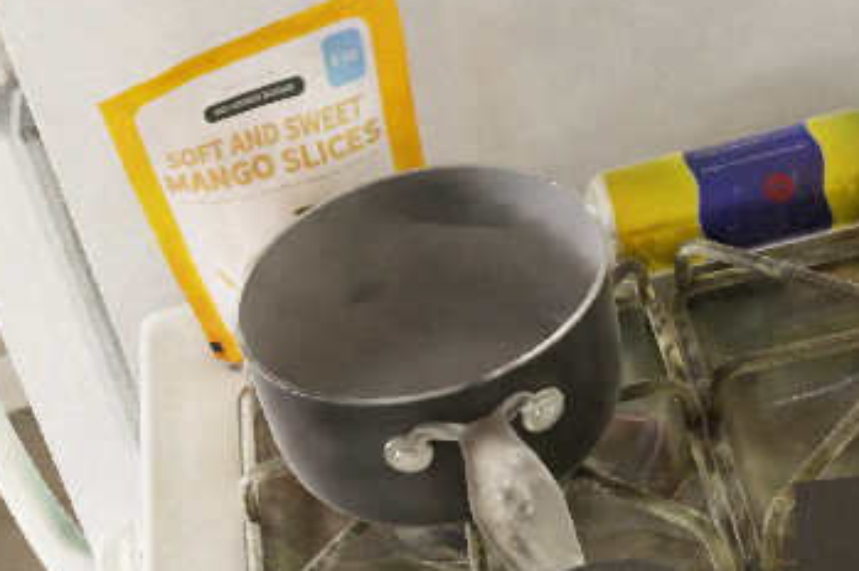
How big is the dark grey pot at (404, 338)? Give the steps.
Physical size ≈ 17.3 cm
Opposite edges: (231, 315), (617, 400)
Size in the image = sqrt((617 - 231)^2 + (400 - 315)^2) = 395 px
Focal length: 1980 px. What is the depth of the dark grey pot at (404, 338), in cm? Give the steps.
Distance from the camera = focal length * physical size / size in the image = 1980 * 17.3 / 395 = 86.7 cm
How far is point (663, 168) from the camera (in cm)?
97.8
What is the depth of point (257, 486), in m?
0.978
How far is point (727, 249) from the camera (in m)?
0.953
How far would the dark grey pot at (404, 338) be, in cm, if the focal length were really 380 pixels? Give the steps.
Distance from the camera = focal length * physical size / size in the image = 380 * 17.3 / 395 = 16.6 cm
